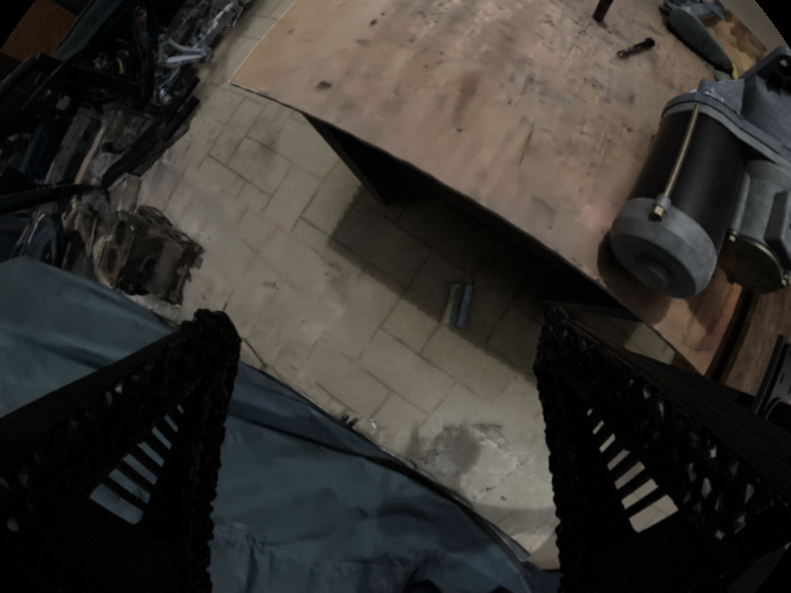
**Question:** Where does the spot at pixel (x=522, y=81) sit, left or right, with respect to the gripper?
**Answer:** Right.

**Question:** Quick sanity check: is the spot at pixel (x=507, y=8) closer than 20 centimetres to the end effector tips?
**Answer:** No.

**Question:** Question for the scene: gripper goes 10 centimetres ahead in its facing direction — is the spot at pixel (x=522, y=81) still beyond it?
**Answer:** Yes.

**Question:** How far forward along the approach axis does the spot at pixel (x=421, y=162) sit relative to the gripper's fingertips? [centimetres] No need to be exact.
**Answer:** About 21 centimetres.

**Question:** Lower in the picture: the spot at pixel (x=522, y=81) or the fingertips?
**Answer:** The fingertips.

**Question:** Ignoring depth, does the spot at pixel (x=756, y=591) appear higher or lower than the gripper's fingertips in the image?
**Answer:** Lower.

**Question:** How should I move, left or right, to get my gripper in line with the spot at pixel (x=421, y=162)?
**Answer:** Right.

